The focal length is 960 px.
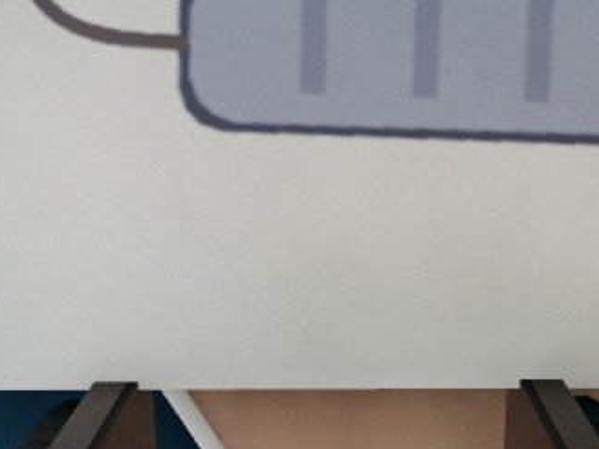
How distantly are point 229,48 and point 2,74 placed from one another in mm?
33

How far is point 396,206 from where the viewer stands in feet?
0.467

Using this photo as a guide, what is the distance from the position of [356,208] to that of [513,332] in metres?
0.030

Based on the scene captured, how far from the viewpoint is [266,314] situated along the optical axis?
0.144 metres

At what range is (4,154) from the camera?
0.145 metres

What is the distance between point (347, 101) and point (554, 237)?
3.7 cm

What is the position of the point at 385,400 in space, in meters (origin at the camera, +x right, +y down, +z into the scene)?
(0.016, 0.033, 0.177)

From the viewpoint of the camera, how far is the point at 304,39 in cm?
14.2

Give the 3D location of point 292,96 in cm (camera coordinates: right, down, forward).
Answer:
(-0.1, -1.9, 14.2)

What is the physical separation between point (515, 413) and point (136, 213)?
65 mm

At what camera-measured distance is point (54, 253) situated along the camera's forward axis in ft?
0.476

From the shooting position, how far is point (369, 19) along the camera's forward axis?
5.57 inches

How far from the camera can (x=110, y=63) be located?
144 mm

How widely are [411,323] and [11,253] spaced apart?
0.060 metres

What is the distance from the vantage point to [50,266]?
145mm

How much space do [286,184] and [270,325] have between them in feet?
0.070

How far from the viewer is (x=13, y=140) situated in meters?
0.145

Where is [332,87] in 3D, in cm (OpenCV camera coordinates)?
(0.5, -2.0, 14.2)
